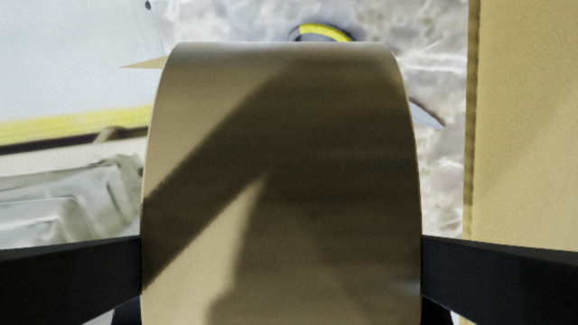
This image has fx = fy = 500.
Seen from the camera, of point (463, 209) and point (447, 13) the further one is point (447, 13).
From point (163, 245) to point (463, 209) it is 6.1 in.
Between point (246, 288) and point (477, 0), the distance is 5.0 in.
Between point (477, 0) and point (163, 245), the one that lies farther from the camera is point (477, 0).
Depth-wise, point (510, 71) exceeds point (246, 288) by 4.2 in.
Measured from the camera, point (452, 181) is 24.5 in away.
